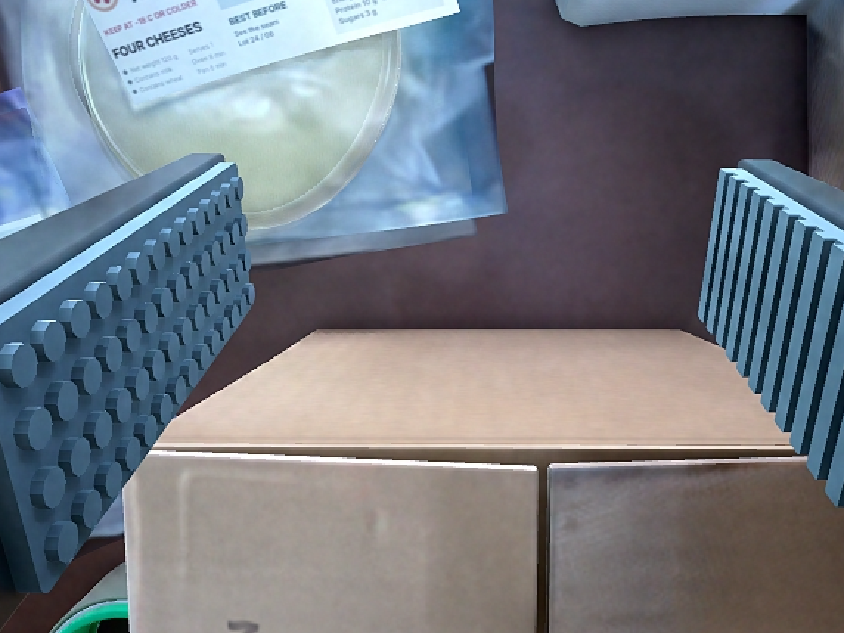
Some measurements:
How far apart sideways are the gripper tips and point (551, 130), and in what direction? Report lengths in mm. 36 mm to the right
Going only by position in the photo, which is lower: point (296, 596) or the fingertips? Point (296, 596)
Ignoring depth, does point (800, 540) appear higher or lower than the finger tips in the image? Lower
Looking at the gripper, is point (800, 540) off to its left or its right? Right
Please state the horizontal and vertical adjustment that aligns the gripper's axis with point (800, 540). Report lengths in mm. 65 mm to the right and 67 mm down
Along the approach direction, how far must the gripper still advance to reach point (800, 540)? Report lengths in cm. 1.2 cm
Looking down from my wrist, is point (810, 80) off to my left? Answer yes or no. No
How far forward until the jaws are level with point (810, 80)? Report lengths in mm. 241 mm
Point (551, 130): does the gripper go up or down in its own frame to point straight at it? Down
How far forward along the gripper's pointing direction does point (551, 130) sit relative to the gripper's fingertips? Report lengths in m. 0.240 m
